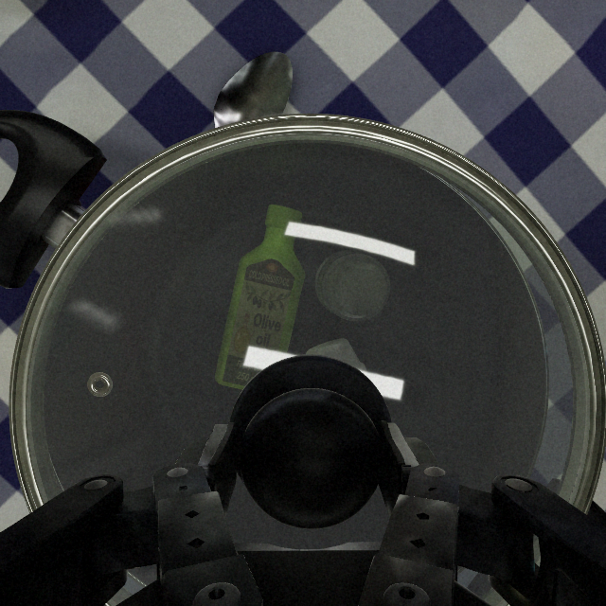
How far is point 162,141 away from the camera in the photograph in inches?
12.62

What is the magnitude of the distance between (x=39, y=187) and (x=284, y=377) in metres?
0.145

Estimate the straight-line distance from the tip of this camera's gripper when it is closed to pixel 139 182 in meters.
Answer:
0.118

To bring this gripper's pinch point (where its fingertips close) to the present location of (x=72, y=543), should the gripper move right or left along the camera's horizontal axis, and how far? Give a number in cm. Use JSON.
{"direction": "left", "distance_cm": 4.9}

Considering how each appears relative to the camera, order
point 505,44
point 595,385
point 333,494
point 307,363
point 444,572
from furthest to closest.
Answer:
point 505,44
point 595,385
point 307,363
point 333,494
point 444,572

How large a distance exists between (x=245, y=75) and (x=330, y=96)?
0.058 meters

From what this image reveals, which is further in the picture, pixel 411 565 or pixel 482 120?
pixel 482 120

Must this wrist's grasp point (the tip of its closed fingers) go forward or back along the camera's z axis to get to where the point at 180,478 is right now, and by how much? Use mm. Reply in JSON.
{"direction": "back", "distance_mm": 52}

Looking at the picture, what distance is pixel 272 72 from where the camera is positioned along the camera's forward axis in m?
0.300

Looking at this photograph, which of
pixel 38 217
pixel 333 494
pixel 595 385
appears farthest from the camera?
pixel 38 217

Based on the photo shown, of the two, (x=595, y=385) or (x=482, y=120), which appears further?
(x=482, y=120)

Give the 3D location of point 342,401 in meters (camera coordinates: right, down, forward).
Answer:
(0.012, 0.031, 0.149)

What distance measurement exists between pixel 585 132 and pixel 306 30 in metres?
0.200

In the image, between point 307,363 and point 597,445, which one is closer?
point 307,363

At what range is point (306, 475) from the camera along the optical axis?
0.461 ft

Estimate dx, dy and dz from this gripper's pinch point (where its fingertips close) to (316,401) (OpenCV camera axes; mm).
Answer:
(3, -19, -18)

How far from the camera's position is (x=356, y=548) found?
0.091 meters

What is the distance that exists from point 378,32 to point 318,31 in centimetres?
4.0

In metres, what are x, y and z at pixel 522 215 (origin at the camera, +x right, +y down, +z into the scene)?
(0.085, -0.034, 0.185)

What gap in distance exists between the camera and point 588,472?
0.193 metres

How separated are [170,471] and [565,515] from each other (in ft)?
0.294

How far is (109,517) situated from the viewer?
0.108 m

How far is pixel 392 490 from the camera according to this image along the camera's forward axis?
13.5cm

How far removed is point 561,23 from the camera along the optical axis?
0.315 meters

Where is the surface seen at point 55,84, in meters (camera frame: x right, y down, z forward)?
(-0.165, -0.146, 0.317)

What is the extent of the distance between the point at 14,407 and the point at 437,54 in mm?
319

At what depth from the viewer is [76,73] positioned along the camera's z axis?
31.6 centimetres
